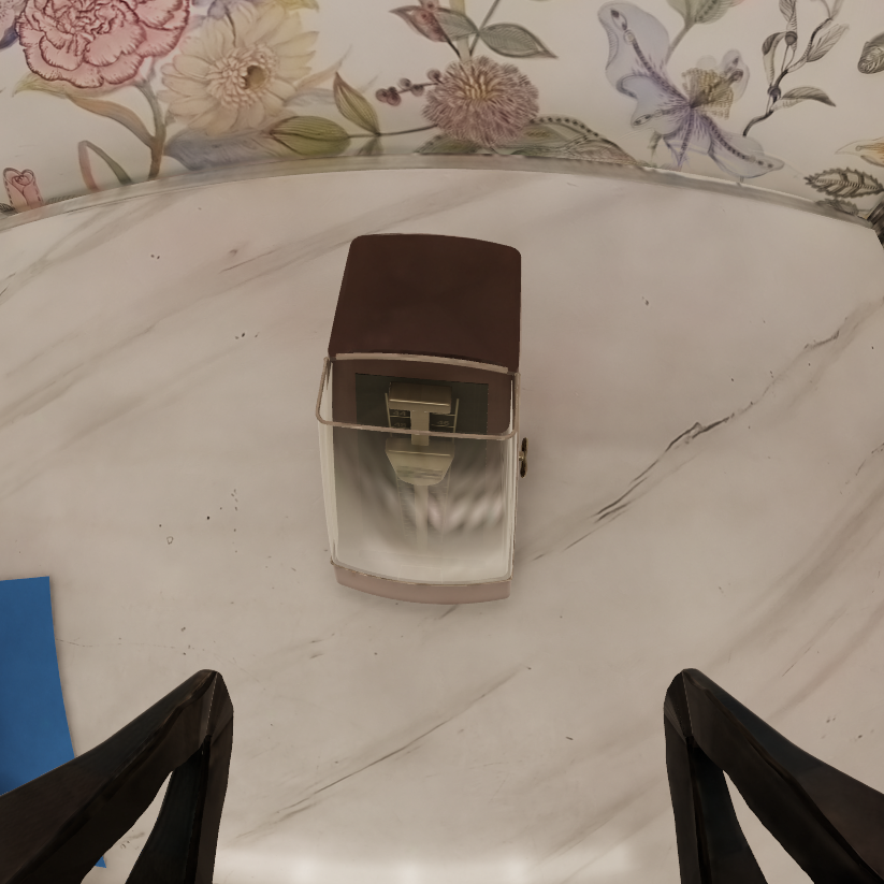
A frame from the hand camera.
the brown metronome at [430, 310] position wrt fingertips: left: 3 millimeters / up: 70 millimeters / forward: 33 millimeters
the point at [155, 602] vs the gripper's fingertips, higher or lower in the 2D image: higher
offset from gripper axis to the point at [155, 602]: left: 171 millimeters / down: 106 millimeters
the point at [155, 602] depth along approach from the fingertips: 137 millimeters
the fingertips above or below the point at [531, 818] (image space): above
